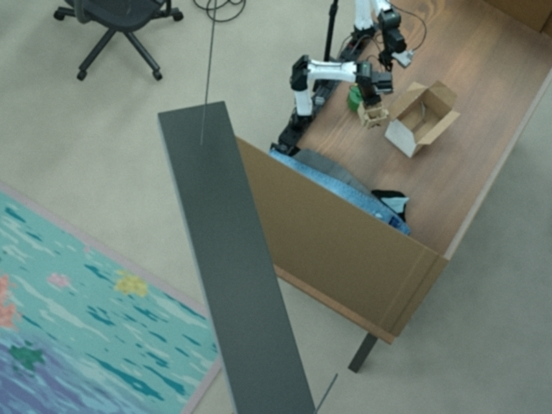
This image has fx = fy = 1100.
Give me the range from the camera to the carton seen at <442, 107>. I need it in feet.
~15.0 ft
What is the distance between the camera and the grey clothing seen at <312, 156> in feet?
~14.7 ft
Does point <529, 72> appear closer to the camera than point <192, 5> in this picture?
Yes
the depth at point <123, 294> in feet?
~16.2 ft
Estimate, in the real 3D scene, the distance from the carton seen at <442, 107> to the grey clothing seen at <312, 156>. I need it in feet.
~1.9 ft
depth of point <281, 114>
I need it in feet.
~17.8 ft
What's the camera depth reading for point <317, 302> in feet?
~16.5 ft
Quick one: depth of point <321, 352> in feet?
~16.1 ft
